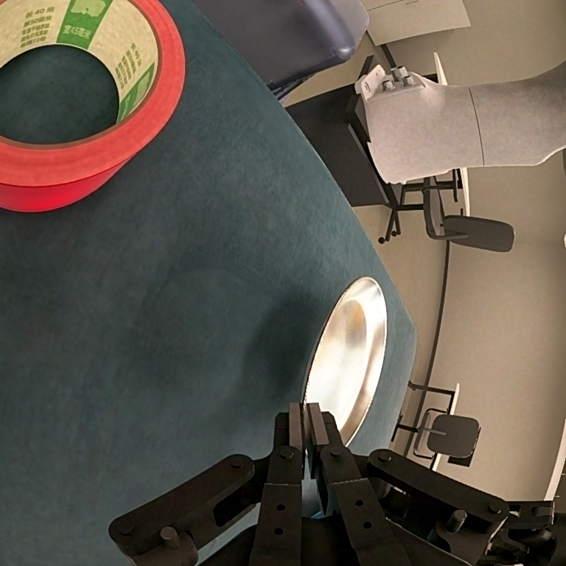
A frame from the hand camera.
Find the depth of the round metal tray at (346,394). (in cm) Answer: 21.0
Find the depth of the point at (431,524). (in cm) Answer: 6.3
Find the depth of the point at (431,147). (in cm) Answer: 27.6
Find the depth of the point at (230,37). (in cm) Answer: 25.8
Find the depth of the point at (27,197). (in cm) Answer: 6.3
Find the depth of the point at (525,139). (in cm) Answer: 20.0
